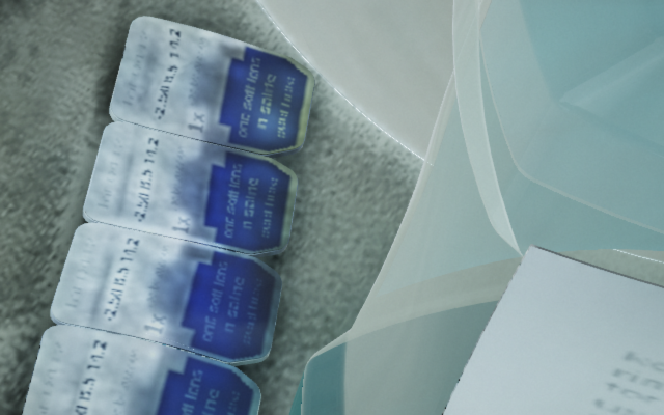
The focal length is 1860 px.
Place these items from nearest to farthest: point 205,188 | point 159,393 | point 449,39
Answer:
point 159,393, point 205,188, point 449,39

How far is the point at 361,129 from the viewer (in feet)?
1.477

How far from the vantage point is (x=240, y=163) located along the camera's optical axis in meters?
0.428

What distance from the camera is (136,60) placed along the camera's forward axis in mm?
436

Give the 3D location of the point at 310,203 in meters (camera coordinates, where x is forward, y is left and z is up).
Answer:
(0.437, 0.005, 0.001)

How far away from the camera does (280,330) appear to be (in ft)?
1.371

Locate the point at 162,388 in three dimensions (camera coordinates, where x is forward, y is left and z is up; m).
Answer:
(0.388, 0.035, -0.038)

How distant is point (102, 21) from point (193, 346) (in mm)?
99

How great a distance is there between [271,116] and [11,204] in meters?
0.064

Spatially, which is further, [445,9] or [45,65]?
[445,9]

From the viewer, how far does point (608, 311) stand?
254mm

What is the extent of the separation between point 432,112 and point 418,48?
0.030m

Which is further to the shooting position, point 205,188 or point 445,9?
point 445,9

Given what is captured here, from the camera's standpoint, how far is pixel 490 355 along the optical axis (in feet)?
0.899

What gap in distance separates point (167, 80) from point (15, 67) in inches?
1.50

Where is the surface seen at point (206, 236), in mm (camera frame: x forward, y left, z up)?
(413, 28, -6)

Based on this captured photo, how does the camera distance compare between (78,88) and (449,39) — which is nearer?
(78,88)

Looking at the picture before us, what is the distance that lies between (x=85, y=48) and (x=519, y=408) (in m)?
0.201

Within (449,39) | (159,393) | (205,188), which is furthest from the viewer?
(449,39)

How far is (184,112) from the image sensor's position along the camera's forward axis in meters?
0.432

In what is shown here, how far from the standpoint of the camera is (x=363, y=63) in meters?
0.580

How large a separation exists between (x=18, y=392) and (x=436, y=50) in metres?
0.260

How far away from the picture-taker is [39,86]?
44.1cm
